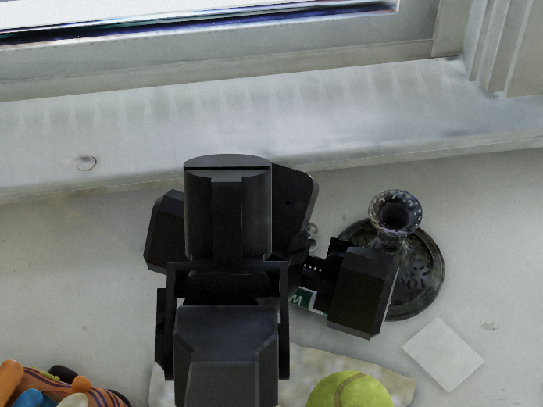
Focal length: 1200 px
Tell me how far into the scene the white flat rectangle @ (444, 366) sits, measured from the camera. Use mm.
=> ~924 mm
From the camera, how far is the black candlestick @ (394, 223)? Use mm.
=> ~924 mm
From this vantage point, how far off is the spot at (59, 405)? Use mm.
=> ~837 mm
Distance, the white flat rectangle @ (444, 366) to the black candlestick @ (394, 223)? Use mm.
=> ~117 mm
Judging from the image, how far is the spot at (59, 405) from the spot at (442, 236)? Use mm.
=> ~345 mm
